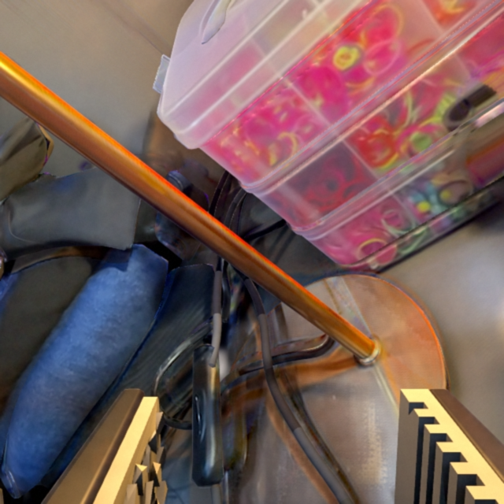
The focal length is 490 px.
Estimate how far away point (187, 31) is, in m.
0.28
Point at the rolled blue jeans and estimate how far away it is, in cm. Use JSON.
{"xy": [49, 390], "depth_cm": 28.9}
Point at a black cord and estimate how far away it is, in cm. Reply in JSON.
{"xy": [261, 316], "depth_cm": 28.1}
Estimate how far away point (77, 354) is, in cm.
29.2
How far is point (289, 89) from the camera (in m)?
0.21
